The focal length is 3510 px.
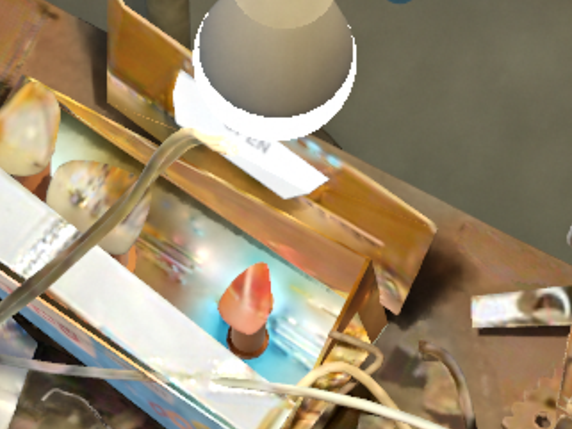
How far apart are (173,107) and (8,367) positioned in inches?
5.83

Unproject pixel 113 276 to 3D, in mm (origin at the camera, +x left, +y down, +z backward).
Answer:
(79, 29, -1613)

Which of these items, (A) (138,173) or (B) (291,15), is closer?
(B) (291,15)

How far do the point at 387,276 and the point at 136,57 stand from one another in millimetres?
159

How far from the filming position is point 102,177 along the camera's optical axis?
1648 millimetres

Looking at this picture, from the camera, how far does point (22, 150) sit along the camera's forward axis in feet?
5.43

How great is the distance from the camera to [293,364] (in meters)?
1.70

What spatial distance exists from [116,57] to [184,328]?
0.16 m

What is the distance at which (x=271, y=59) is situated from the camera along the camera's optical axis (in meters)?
1.25

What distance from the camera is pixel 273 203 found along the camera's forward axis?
1.69 m

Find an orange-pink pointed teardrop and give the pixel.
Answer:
[255, 291]

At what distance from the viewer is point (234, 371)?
1.60 meters

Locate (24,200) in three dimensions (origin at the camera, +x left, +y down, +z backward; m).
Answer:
(0.121, -0.007, -1.624)

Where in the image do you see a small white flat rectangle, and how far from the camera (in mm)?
(535, 303), 1699 mm

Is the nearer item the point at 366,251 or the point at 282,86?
the point at 282,86

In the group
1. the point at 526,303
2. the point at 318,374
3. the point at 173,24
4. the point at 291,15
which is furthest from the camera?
the point at 173,24

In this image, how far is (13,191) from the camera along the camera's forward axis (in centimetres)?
162.6

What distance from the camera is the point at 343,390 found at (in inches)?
63.32

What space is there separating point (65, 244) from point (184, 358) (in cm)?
7.8
